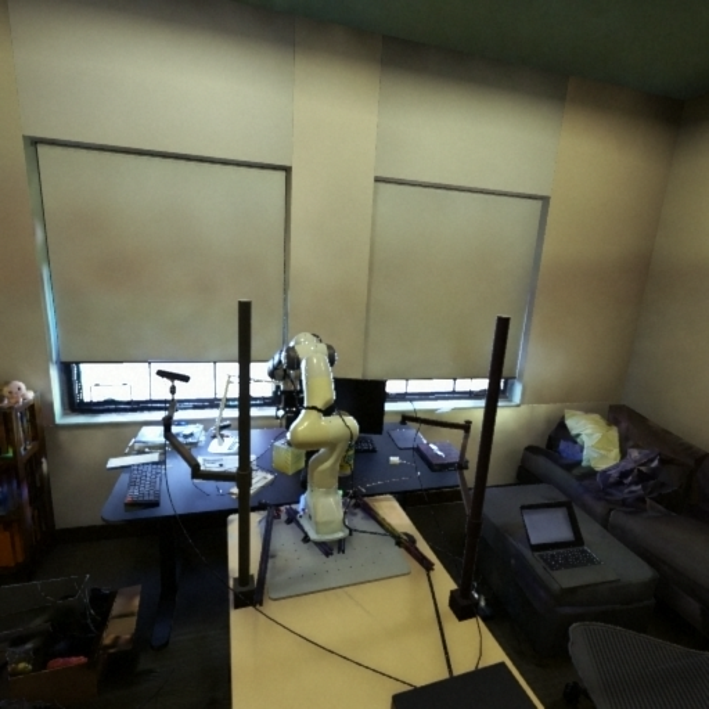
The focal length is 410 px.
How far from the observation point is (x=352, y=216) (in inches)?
95.27

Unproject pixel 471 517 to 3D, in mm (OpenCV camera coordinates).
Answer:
(321, 446, 1113)

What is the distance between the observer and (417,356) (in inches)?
110.64

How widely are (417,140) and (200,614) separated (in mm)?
2827

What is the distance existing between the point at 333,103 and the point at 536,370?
224.4 cm

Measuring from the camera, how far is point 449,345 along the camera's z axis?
2852 millimetres

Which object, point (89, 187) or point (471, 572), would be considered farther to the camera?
point (89, 187)

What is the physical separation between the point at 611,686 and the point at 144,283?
2.705m

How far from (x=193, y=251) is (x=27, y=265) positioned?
0.798 metres

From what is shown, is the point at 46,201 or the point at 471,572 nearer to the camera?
the point at 471,572

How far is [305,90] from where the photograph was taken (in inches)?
86.77

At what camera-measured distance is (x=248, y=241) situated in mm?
2364

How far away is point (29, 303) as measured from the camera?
2104mm

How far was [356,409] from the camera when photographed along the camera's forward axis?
2230mm

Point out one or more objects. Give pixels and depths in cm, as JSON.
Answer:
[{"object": "laptop", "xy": [562, 549], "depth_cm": 197.0}, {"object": "book", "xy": [435, 463], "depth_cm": 205.5}, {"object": "wipe box", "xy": [287, 456], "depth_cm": 193.5}, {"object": "white desk lamp", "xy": [213, 446], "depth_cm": 216.7}, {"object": "keyboard", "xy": [140, 493], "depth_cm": 164.9}]

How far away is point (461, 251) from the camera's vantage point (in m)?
2.715

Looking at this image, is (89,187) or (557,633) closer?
(557,633)

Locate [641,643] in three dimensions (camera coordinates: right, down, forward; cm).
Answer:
(109.2, 109.7, 154.3)
